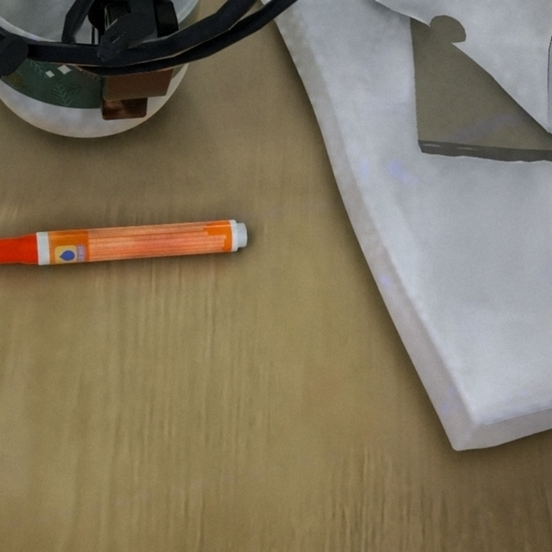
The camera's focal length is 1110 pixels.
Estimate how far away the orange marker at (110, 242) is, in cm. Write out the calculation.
Real size ~ 10.4 cm
Edge pixels: (38, 248), (246, 233)
Size in pixels = sqrt((246 - 38)**2 + (248 - 233)**2) = 209 px
Depth = focal length * real size / size in pixels = 1110 * 10.4 / 209 = 55.2 cm
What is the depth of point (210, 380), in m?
0.529
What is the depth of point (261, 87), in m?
0.625
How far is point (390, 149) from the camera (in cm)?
56.2
